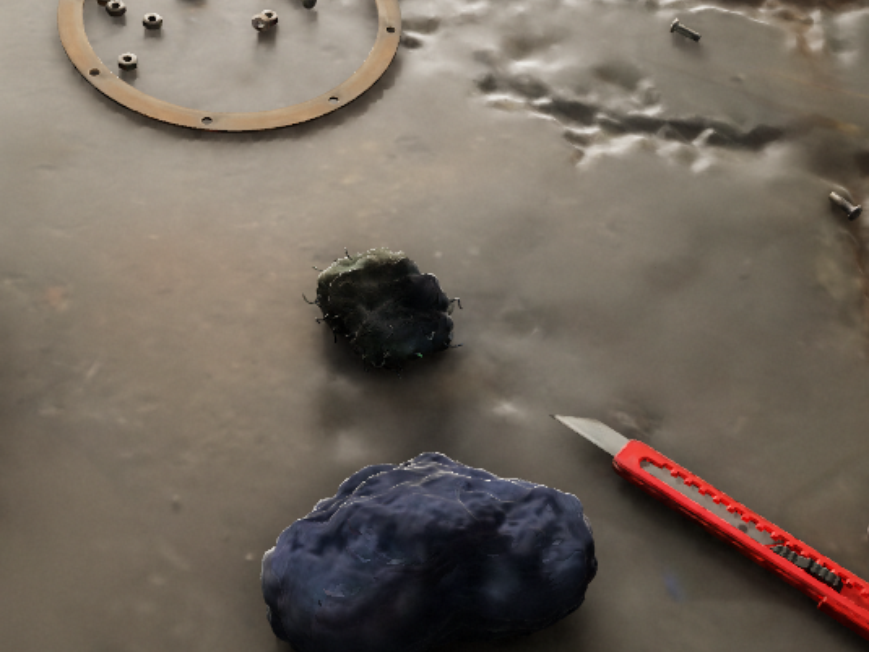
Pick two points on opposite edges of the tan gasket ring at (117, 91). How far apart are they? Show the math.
Physical size ≈ 13.9 cm
Edges: (57, 21), (401, 21)
Size in the image = 401 − 57 = 344 px
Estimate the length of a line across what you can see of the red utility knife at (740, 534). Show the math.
Physical size ≈ 1.3 cm
Edges: (733, 547), (755, 513)
Size in the image = √((755 − 733)² + (547 − 513)²) = 40 px
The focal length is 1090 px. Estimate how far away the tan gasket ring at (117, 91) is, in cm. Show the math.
Distance = focal length × physical size / size in the image = 1090 × 13.9 / 344 = 44.0 cm
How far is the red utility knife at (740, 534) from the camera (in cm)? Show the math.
Distance = focal length × physical size / size in the image = 1090 × 1.3 / 40 = 35.4 cm
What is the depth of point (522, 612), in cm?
29.1
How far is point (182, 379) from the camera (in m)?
0.354
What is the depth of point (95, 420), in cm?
34.1
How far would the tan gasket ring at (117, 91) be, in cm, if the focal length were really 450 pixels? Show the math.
Distance = focal length × physical size / size in the image = 450 × 13.9 / 344 = 18.2 cm
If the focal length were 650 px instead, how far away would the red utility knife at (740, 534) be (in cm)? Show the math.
Distance = focal length × physical size / size in the image = 650 × 1.3 / 40 = 21.1 cm
